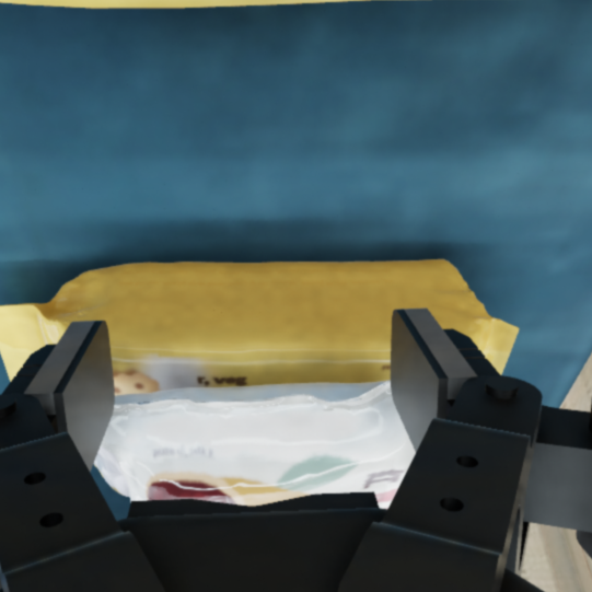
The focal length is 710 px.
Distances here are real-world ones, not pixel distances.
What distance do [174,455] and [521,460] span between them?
0.348ft

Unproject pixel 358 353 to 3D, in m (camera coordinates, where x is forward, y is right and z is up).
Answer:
(0.195, 0.017, -0.016)

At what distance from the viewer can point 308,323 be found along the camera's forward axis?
19.8 cm

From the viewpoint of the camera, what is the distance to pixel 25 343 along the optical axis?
0.215 metres

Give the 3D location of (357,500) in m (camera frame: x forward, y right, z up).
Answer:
(0.090, 0.008, -0.026)

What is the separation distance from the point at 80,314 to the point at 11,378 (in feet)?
0.157

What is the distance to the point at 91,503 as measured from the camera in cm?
7.8

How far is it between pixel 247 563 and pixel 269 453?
0.096 m

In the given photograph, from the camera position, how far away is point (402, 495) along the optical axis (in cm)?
7.9

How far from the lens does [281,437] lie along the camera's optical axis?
0.173m

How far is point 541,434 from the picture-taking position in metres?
0.110

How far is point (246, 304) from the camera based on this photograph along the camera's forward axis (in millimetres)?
202

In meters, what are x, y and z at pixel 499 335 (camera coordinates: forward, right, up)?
(0.206, 0.058, -0.011)

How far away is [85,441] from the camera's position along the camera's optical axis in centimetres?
13.1

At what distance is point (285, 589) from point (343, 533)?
0.011 m

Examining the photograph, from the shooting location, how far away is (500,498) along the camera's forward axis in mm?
78
